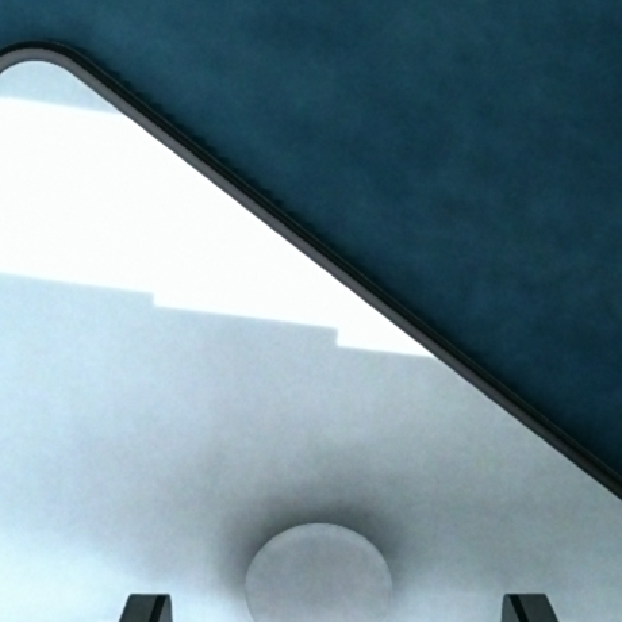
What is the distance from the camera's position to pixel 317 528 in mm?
161

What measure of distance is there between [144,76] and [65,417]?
0.068 metres

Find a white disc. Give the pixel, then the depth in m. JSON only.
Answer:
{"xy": [319, 584], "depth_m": 0.161}

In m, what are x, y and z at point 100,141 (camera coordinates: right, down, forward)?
(-0.038, -0.031, 0.150)

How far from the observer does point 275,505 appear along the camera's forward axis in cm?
17.0

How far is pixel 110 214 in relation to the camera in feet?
0.505

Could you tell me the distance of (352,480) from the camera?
169 millimetres

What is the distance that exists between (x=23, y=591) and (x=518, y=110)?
0.140 metres

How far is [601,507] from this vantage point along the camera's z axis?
0.560ft

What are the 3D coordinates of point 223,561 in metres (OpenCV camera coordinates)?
(-0.018, 0.053, 0.174)

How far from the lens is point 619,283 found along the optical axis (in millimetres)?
162

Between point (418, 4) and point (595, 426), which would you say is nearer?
point (418, 4)

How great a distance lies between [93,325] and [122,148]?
0.113ft

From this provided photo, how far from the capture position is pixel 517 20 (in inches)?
5.85

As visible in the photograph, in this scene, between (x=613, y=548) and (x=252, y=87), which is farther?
(x=613, y=548)

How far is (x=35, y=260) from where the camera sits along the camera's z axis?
6.15 inches

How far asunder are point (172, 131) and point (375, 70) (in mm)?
38
